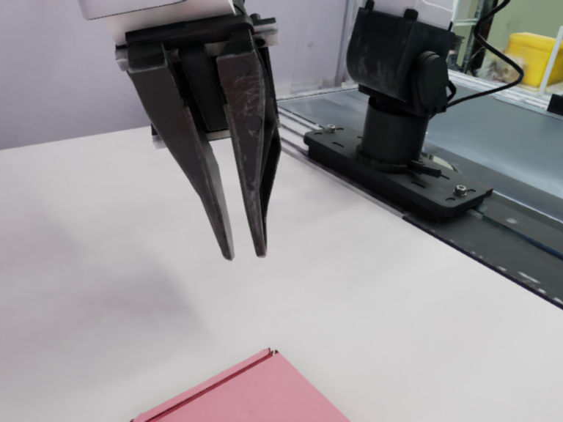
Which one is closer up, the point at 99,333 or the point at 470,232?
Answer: Measured from the camera, the closer of the point at 99,333 and the point at 470,232 is the point at 99,333.
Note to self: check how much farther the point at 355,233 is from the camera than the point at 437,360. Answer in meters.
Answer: The camera's distance to the point at 355,233 is greater than its distance to the point at 437,360 by 0.125 m.
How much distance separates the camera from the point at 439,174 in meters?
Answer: Along the camera's viewing axis, the point at 439,174 is 0.471 m out.
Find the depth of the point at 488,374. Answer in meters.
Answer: The camera is separated from the point at 488,374 by 0.302 m.
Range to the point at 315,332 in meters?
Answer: In camera coordinates, the point at 315,332 has a depth of 0.322 m.
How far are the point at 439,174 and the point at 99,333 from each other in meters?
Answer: From the point at 439,174 to the point at 99,333 it is 0.326 m.
